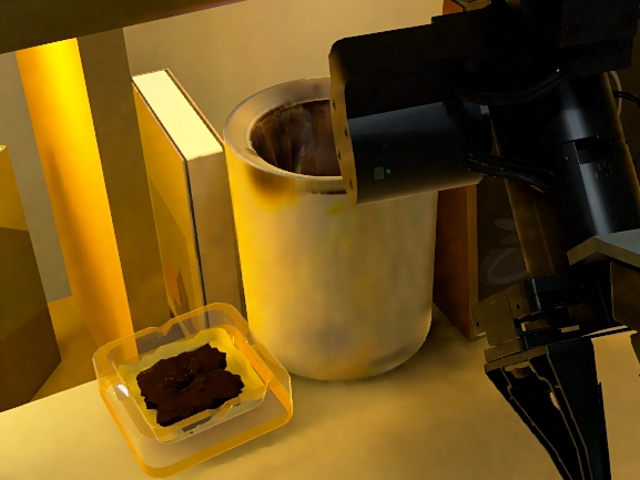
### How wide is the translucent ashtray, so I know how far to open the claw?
Roughly 4.0 in

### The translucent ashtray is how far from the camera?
Roughly 23.6 in

